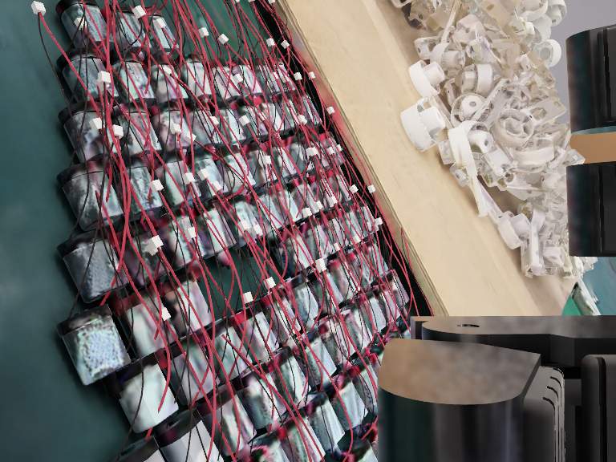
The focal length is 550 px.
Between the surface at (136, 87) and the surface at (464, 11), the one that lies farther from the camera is the surface at (464, 11).
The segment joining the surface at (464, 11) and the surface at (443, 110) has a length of 133 mm.
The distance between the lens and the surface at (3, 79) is 197 mm.
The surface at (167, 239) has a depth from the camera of 212 mm.
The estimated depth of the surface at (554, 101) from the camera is 580 mm.
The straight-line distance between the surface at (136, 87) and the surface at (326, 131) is 132 mm.
